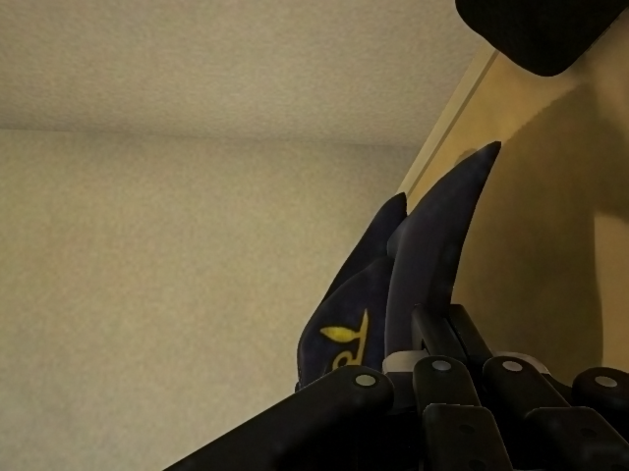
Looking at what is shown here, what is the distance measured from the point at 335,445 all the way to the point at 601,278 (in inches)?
7.92

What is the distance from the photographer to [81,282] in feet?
1.777

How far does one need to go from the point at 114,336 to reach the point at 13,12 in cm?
29.6

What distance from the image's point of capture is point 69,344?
51.6 centimetres

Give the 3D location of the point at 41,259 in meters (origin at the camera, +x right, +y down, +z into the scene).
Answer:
(-0.271, 0.024, 0.544)

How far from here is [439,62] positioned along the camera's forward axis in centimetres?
53.8

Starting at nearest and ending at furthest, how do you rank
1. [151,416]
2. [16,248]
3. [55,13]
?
[55,13]
[151,416]
[16,248]

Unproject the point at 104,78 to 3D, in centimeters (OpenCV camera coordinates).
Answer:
(-20.3, -15.2, 53.0)

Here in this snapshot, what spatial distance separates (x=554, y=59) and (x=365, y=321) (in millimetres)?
157

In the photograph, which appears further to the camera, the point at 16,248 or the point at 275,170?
the point at 275,170

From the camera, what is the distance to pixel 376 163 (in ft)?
2.154

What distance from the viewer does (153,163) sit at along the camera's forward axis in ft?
1.994

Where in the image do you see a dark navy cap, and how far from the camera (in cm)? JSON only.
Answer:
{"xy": [379, 324], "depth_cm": 23.5}

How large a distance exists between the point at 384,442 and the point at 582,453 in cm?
4.0

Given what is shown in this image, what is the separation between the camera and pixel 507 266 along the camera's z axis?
34.8 cm

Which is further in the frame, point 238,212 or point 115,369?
point 238,212

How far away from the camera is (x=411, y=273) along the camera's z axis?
0.174 m

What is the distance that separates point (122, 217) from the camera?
0.576 meters
